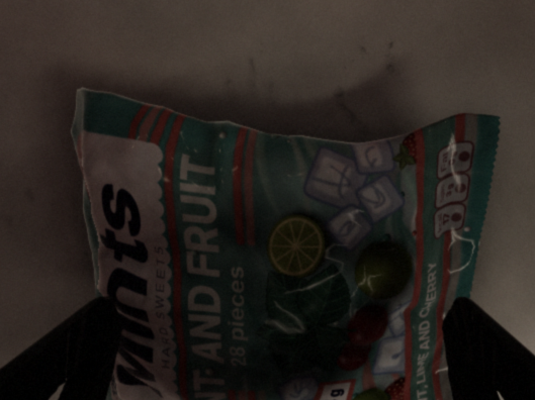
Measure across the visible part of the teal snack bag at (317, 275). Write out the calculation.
Physical size ≈ 13.5 cm
Edges: (93, 261), (471, 286)
Size in pixels = √((471 − 93)² + (286 − 261)²) = 379 px
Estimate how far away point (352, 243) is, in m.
0.11
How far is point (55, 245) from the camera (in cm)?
15.0
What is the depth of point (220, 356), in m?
0.12
